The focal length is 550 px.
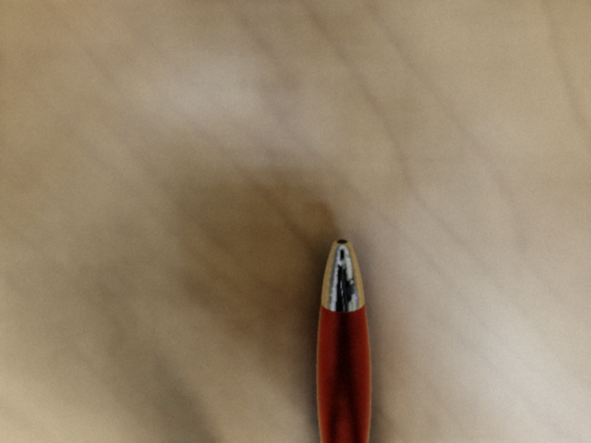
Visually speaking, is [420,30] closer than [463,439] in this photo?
Yes

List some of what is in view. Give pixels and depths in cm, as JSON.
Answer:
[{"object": "red pen", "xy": [339, 406], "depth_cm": 13.0}]

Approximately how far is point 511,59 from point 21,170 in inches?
4.46

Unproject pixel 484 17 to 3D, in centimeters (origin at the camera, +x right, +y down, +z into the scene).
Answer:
(4.0, -4.3, 11.6)

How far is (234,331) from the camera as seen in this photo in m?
0.140

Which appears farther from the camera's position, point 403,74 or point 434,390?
point 434,390

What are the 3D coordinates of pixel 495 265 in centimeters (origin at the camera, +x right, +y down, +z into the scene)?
(4.8, 1.1, 13.2)

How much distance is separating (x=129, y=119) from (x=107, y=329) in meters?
0.054

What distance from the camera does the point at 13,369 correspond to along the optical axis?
14.6 centimetres

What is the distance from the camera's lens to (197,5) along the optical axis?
0.386 ft

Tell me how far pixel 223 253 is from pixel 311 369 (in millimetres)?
38

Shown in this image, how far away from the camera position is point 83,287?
0.138 metres

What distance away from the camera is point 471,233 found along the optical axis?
130 millimetres

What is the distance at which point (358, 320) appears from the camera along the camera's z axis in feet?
0.412

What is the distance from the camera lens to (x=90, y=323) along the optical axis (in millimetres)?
141

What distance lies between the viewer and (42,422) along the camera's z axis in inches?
5.92

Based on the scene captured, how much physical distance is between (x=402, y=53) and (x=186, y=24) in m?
0.047
